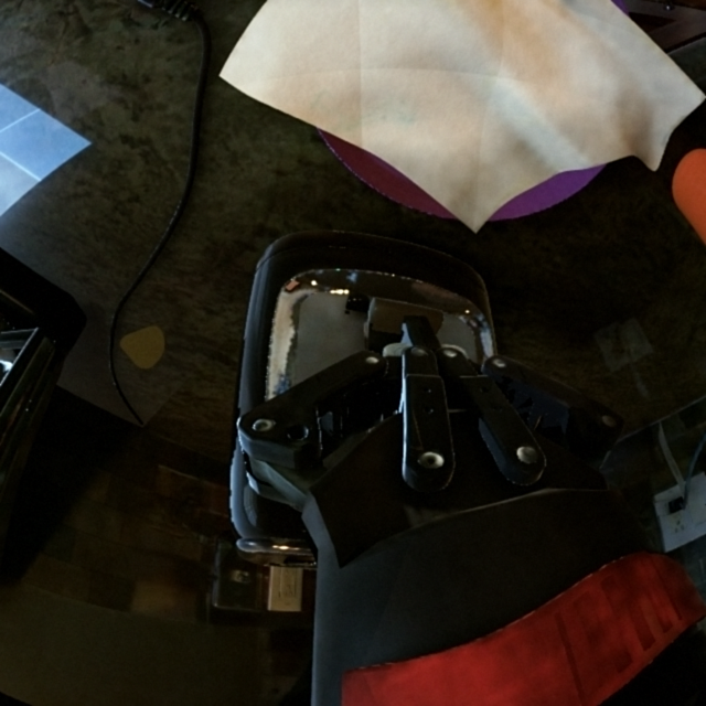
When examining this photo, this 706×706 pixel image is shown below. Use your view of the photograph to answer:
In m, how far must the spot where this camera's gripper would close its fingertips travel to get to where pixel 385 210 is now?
0.088

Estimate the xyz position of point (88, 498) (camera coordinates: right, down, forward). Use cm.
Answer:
(-37.3, 20.5, 36.0)

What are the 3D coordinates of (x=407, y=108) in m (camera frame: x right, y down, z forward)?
(0.027, -0.120, 0.140)

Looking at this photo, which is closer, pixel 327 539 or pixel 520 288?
pixel 327 539

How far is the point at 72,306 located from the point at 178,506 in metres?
0.357

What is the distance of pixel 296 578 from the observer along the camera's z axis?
0.536m

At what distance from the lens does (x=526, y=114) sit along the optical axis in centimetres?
12.9

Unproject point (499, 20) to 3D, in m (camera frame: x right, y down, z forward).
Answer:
(0.063, -0.144, 0.091)

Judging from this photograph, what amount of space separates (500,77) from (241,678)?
2.480ft

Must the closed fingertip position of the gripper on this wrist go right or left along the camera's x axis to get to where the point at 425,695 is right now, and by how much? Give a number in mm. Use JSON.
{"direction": "left", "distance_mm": 22}

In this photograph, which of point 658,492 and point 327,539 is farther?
point 658,492

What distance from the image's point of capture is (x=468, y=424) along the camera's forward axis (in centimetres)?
9.6

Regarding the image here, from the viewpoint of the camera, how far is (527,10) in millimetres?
89

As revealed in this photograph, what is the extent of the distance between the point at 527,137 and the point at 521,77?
0.125ft

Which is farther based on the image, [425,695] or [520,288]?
[520,288]

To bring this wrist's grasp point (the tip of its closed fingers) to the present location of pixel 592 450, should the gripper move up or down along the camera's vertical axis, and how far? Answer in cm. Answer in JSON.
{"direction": "down", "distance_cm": 4.0}

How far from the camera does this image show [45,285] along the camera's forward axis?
9.03 inches

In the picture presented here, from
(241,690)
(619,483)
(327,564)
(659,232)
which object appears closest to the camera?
(327,564)

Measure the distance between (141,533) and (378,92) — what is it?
1.873ft

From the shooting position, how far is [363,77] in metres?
0.124

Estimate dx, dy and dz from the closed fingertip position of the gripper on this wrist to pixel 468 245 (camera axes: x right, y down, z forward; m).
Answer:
(0.050, -0.065, 0.052)

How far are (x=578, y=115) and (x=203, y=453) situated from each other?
0.635 meters

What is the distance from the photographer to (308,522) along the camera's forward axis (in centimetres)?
7.2

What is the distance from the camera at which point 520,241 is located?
0.219m

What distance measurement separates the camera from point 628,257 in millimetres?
219

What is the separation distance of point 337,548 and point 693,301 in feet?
1.413

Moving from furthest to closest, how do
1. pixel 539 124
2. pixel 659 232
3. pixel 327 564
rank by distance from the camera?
pixel 659 232 → pixel 539 124 → pixel 327 564
